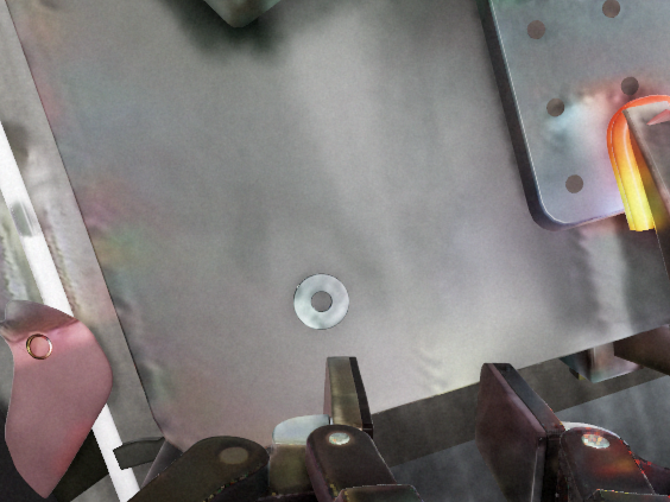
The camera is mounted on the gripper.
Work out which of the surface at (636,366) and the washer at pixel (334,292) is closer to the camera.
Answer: The washer at pixel (334,292)
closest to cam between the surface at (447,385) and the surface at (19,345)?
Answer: The surface at (447,385)
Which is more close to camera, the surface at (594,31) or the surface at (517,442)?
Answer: The surface at (517,442)
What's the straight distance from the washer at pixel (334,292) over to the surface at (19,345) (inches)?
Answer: 34.1in
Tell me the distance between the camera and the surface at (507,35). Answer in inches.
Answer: 8.9in
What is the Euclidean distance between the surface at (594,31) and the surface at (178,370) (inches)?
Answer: 6.9in
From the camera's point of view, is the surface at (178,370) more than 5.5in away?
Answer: Yes
